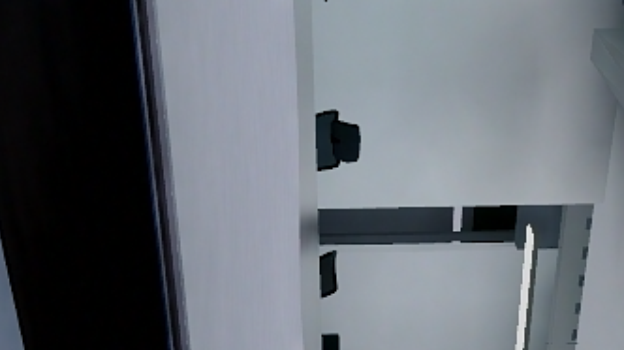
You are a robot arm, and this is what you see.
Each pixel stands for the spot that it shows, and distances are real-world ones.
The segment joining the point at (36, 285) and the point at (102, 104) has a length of one inch.
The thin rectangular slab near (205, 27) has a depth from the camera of three inches.
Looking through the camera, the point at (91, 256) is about four inches away.
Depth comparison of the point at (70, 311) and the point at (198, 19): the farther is the point at (70, 311).
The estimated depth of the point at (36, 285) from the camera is four inches.
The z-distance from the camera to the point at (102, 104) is four inches.
